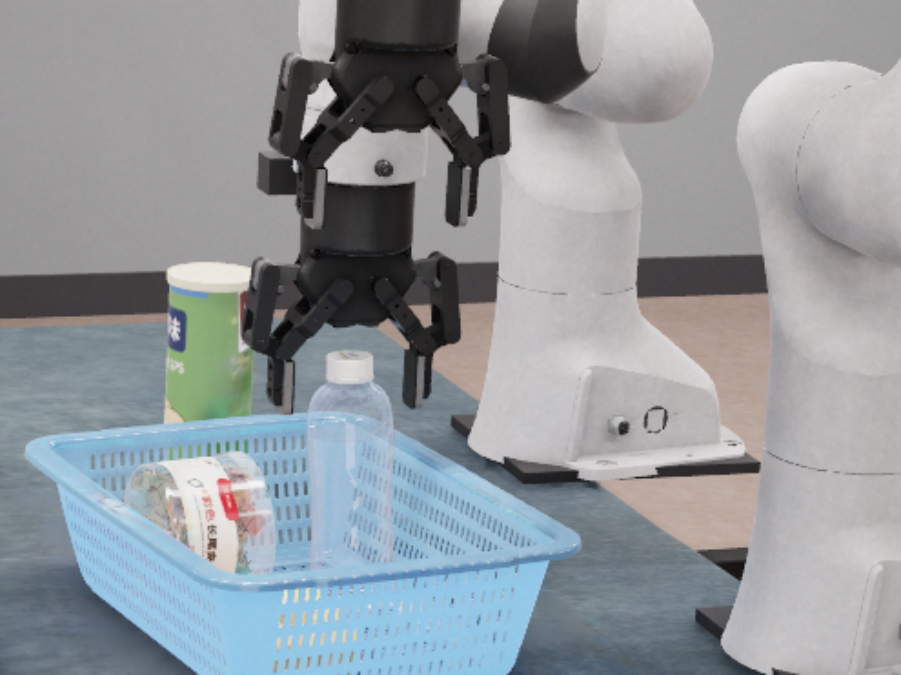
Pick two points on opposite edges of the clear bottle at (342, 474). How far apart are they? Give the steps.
Real size ~ 5.4 cm
Edges: (311, 474), (390, 474)
Size in pixels = 390 - 311 = 79 px
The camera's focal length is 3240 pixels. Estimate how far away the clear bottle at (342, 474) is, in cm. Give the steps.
Depth = focal length * real size / size in pixels = 3240 * 5.4 / 79 = 221.5 cm
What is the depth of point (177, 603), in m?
2.054
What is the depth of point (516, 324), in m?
2.559
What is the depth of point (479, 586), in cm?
204.3
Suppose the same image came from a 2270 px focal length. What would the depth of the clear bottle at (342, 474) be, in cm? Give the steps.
Depth = focal length * real size / size in pixels = 2270 * 5.4 / 79 = 155.2 cm
